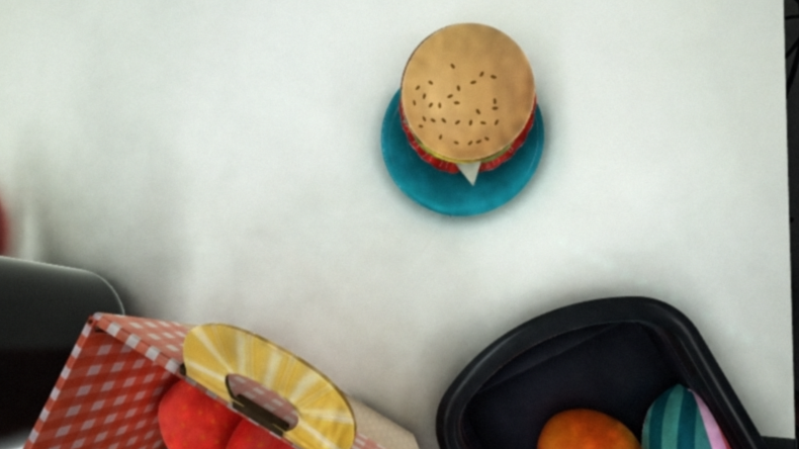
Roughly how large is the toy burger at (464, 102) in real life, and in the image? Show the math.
Actual span ≈ 8.2 cm
Edge pixels: (433, 166), (500, 31)
Span in the image = sqrt((500 - 433)^2 + (166 - 31)^2) = 151 px
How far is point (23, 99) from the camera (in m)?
0.29
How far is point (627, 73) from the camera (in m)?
0.24
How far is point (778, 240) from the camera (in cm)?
23.2
